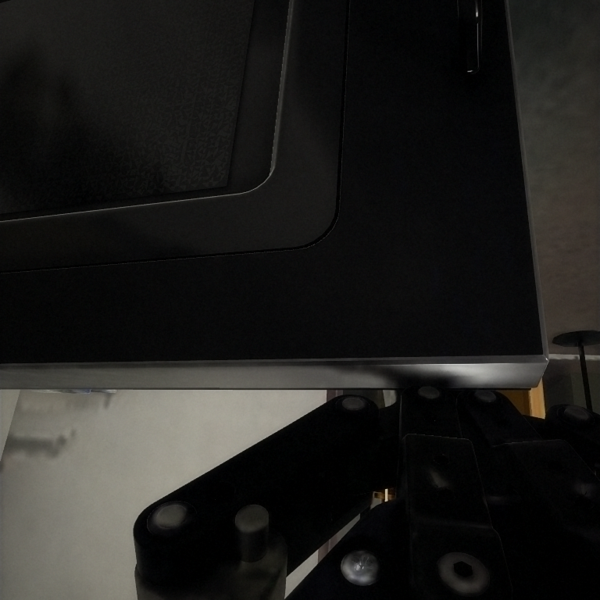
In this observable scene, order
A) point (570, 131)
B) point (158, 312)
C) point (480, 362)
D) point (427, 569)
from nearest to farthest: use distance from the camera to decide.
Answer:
point (427, 569)
point (480, 362)
point (158, 312)
point (570, 131)

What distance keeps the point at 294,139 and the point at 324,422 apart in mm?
76

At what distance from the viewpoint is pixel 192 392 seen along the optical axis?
915 millimetres

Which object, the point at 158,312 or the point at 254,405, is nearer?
the point at 158,312

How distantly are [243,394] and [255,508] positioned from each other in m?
0.82

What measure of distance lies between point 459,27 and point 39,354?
13.0 centimetres

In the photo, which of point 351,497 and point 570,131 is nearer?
point 351,497

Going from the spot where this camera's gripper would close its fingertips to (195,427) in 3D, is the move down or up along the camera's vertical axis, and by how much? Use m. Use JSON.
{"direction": "down", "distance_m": 0.197}

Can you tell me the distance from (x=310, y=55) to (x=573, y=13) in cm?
145.6

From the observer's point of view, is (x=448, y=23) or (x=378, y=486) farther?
(x=448, y=23)

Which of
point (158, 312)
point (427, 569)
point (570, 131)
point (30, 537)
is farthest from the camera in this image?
point (570, 131)

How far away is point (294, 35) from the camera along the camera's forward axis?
0.519ft

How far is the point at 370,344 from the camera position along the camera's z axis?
4.42 inches

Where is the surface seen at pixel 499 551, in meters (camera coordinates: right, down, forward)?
(0.026, 0.033, 0.070)

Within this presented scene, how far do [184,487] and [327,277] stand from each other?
5.5 cm

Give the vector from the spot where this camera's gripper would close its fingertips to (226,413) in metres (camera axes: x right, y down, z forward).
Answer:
(-0.163, 0.173, 0.721)

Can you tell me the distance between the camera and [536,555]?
0.266ft

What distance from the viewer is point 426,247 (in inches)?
4.62

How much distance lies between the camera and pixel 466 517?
0.259ft

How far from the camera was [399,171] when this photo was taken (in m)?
0.13

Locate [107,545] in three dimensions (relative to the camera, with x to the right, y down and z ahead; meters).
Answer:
(-0.307, 0.392, 0.839)

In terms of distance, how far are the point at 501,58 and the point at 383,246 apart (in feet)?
0.19

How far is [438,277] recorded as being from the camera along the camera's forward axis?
4.47 inches

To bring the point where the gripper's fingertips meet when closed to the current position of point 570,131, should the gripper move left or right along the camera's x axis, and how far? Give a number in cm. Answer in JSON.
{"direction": "right", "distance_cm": 81.3}

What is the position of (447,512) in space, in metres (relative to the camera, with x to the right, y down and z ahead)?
(0.022, 0.032, 0.080)

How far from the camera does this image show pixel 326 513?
0.11 meters

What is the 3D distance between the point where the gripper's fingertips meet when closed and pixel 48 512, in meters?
0.91
